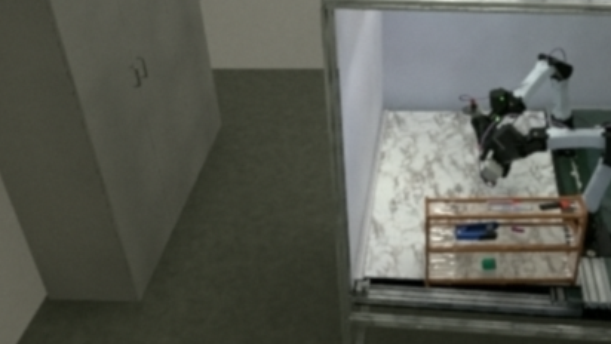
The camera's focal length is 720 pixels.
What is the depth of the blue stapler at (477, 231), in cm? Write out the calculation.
Physical span ≈ 13.1 cm
Opposite edges: (453, 234), (493, 230)
Span in the image = √((493 − 453)² + (234 − 230)²) = 40 px
Distance = focal length × physical span ÷ span in the image = 720 × 13.1 ÷ 40 = 235.8 cm
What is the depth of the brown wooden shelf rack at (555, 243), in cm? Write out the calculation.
Physical span ≈ 49.7 cm
Opposite edges: (424, 241), (583, 240)
Span in the image = √((583 − 424)² + (241 − 240)²) = 159 px
Distance = focal length × physical span ÷ span in the image = 720 × 49.7 ÷ 159 = 225.1 cm
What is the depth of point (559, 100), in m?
2.878
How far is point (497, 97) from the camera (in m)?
2.659
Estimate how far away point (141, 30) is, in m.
3.444
